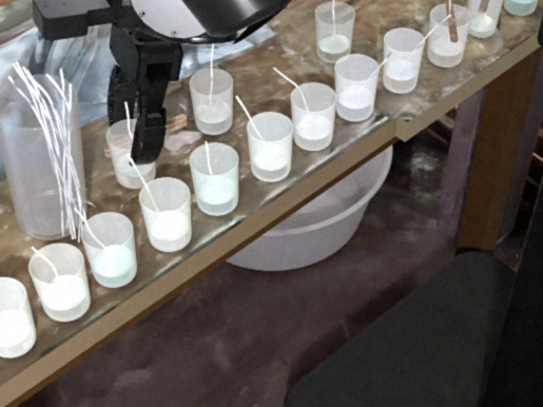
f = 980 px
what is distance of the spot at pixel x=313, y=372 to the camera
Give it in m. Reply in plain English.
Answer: The depth of the spot at pixel x=313, y=372 is 1.79 m.
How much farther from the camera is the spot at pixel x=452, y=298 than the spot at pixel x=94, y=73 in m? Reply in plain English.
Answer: The depth gap between the spot at pixel x=94, y=73 and the farther spot at pixel x=452, y=298 is 0.57 m.
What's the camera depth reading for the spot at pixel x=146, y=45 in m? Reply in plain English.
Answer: The distance between the lens and the spot at pixel x=146, y=45 is 1.08 m.
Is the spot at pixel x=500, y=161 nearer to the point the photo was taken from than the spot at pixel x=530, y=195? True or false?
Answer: true
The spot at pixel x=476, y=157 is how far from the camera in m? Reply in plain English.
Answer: In this image, the depth of the spot at pixel x=476, y=157 is roughly 1.91 m.
